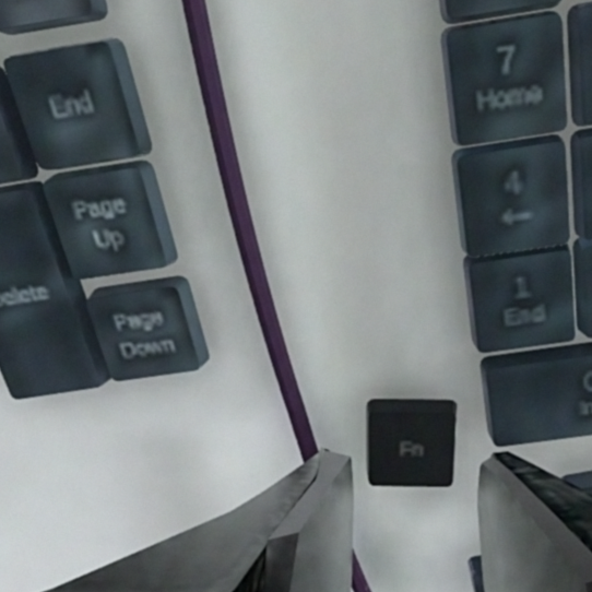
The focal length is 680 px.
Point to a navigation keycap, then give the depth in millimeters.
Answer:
[97, 214], 107 millimeters

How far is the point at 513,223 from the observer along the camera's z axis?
9.9cm

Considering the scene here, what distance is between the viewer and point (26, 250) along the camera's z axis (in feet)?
0.36

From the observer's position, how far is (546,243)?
9.9 cm

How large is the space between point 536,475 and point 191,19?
3.02 inches

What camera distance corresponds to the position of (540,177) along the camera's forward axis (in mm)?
96

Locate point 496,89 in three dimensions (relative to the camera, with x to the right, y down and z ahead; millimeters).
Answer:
(28, -29, 93)

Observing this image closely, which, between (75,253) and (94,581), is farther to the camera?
(75,253)

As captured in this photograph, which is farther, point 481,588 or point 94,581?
point 481,588

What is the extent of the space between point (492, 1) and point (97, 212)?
0.207 ft

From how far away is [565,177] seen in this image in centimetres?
9.6

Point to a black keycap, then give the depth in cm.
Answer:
(415, 437), 11.2 cm

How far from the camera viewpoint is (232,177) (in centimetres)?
10.6

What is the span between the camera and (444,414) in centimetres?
11.0

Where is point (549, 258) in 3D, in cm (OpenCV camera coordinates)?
(3.9, -0.6, 10.0)

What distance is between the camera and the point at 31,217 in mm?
109

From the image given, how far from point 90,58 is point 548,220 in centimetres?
6.8
